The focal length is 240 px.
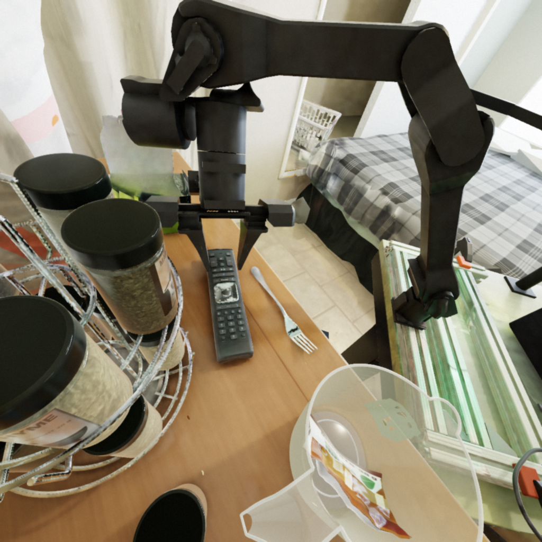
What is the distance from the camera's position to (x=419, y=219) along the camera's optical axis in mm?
1173

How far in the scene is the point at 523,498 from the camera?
0.369 meters

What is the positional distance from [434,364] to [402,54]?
0.531 m

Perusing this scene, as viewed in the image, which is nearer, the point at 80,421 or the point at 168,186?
the point at 80,421

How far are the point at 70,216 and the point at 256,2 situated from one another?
54.95 inches

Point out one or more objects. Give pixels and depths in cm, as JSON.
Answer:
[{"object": "black remote", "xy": [231, 326], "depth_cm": 32.0}, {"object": "wire spice rack", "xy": [150, 388], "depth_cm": 27.3}, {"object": "laundry basket", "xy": [310, 136], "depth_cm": 195.0}, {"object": "utensil", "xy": [289, 326], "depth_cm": 36.3}]

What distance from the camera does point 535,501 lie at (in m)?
0.370

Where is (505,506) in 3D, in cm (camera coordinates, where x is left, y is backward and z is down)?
(-35.6, -35.8, 35.9)

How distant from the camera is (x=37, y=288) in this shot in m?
0.293

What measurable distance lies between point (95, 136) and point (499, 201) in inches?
82.85

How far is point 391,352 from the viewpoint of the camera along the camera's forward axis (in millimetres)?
515

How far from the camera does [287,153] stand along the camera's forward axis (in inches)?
64.58

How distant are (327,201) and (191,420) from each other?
164.2 centimetres

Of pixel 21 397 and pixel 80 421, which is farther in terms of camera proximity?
pixel 80 421

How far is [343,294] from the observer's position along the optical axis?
159.4 cm

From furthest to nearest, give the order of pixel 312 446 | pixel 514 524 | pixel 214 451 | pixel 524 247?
pixel 524 247, pixel 514 524, pixel 214 451, pixel 312 446

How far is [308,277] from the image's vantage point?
1.632 m

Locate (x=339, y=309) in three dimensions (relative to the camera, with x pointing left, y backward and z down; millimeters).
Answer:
(-436, -1508, 246)
